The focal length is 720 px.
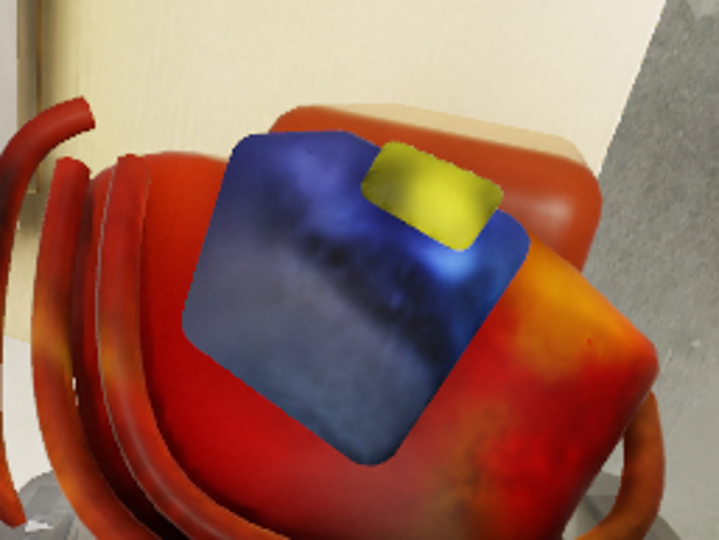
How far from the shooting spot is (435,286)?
0.319ft

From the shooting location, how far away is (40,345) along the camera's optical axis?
9.9 centimetres

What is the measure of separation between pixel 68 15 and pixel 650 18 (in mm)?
169

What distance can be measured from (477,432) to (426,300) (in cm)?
1.9

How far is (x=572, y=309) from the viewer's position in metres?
0.107

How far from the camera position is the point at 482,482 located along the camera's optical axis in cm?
9.6

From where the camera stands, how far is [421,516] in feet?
0.307

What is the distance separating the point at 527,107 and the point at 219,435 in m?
0.153

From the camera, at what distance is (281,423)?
0.097 m

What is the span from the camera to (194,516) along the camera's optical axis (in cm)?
8.7

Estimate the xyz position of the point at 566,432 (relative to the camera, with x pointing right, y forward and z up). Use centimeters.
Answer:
(2.9, 10.2, -2.4)

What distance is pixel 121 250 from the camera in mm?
100

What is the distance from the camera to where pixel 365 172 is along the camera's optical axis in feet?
0.331

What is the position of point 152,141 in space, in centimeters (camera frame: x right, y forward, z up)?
(-6.8, 24.5, 3.9)

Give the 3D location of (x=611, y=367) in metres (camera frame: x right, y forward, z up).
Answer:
(0.036, 0.106, -0.015)
